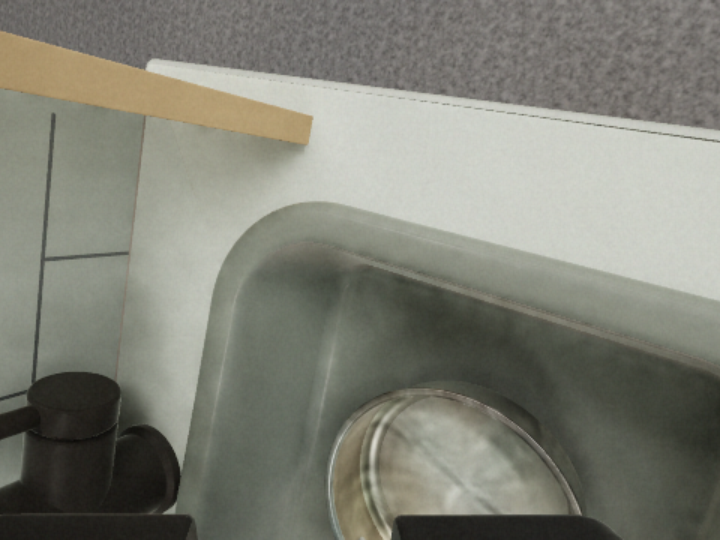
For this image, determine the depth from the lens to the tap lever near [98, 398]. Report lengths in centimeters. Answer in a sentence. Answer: The depth at the tap lever near [98, 398] is 17.2 cm.
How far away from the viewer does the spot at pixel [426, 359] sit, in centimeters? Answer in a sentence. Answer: The range from the camera to the spot at pixel [426, 359] is 22.5 cm.
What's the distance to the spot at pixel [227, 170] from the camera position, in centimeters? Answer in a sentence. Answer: The spot at pixel [227, 170] lies at roughly 18.4 cm from the camera.
